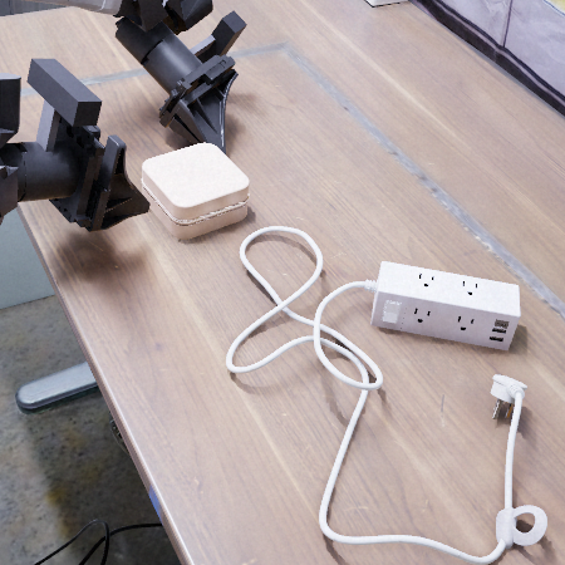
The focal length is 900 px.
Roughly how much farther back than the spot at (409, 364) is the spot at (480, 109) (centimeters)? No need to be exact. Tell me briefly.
Just about 35 cm.
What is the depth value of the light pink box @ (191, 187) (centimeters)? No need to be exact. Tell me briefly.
Close to 98 cm.
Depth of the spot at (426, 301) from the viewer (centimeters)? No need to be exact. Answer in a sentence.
The camera is 89 cm from the spot at (426, 301).
